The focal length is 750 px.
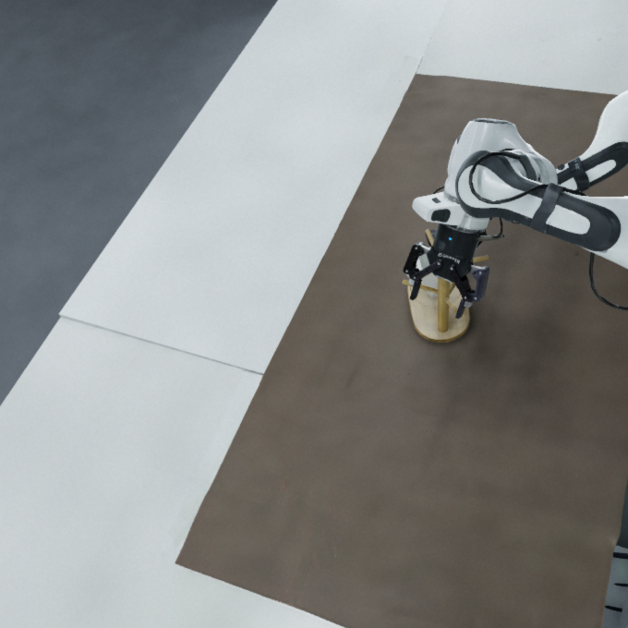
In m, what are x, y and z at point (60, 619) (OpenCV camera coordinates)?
(-0.505, 0.609, 1.480)

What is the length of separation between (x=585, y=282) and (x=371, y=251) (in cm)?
51.7

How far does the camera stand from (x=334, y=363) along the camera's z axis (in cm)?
173.7

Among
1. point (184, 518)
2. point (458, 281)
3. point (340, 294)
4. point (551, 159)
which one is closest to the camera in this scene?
point (458, 281)

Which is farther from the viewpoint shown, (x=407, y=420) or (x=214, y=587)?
(x=407, y=420)

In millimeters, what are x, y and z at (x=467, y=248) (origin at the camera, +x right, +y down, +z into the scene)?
(263, -111, 1295)

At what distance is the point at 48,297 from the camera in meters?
3.015

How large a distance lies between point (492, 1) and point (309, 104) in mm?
734

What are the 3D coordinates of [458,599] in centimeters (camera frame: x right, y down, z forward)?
(26.7, 52.7, 138.4)

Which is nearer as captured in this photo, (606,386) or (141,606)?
(141,606)

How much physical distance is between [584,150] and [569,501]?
1.005m

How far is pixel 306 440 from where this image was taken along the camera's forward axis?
162.7 centimetres

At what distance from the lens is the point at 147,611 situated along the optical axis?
1462 mm

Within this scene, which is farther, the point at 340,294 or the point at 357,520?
the point at 340,294

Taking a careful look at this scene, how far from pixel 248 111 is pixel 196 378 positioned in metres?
0.966

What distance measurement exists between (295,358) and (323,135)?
0.784 m

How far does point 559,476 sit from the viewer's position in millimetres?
1493

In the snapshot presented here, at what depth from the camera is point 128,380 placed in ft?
5.906

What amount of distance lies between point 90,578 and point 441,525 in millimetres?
719

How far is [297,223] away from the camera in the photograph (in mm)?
2020

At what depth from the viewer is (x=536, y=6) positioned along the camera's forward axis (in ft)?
8.024

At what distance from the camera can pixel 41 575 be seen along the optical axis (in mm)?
1540

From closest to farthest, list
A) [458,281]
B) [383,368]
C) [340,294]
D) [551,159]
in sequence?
[458,281] → [383,368] → [340,294] → [551,159]
